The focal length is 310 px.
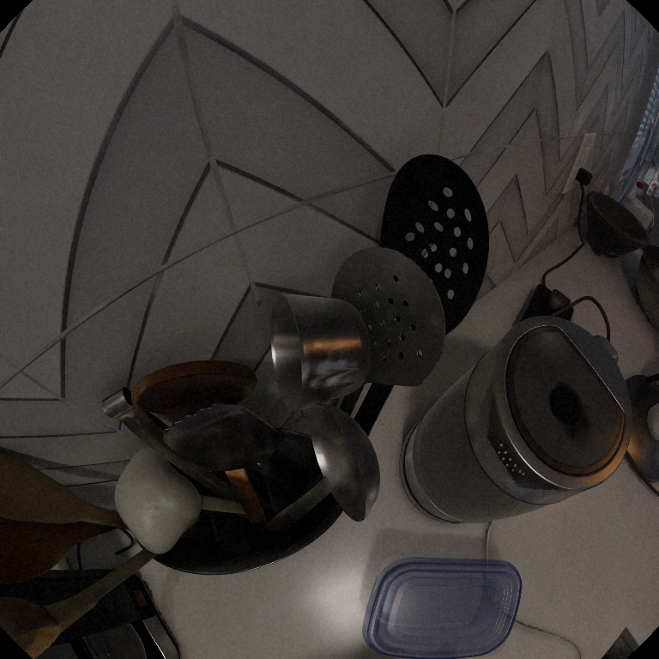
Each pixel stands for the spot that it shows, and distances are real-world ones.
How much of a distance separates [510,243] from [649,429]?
42.3cm

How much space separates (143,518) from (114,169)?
22.3 cm

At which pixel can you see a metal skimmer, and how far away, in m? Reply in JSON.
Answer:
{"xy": [431, 338], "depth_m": 0.150}

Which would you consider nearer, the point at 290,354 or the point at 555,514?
the point at 290,354

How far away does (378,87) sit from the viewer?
0.12 m

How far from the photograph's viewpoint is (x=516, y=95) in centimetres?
17.0

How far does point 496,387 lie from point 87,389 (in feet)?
0.82

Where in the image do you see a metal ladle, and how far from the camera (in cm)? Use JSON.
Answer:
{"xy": [346, 463], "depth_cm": 17.3}

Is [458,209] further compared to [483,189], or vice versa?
[483,189]

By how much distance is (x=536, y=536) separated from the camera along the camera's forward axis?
269 millimetres

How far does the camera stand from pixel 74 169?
0.248 feet

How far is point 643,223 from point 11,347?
3.833ft

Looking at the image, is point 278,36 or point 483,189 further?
point 483,189

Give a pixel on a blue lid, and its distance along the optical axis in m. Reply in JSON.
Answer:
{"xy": [436, 597], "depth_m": 0.203}

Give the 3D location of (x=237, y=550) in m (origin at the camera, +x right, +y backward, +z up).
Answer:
(-0.095, -0.247, -0.227)

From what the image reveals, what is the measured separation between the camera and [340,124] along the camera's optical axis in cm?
13.1

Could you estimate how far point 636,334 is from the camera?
42.2 cm

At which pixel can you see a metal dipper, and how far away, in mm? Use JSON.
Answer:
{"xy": [311, 367], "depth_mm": 138}

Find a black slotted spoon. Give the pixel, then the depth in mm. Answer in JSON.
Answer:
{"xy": [404, 195], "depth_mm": 152}

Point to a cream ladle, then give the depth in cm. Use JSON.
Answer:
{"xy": [154, 480], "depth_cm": 18.6}

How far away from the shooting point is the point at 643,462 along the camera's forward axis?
27.6 cm

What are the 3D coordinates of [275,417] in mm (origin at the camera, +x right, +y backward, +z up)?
(-63, -342, -102)

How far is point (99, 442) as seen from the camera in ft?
0.61
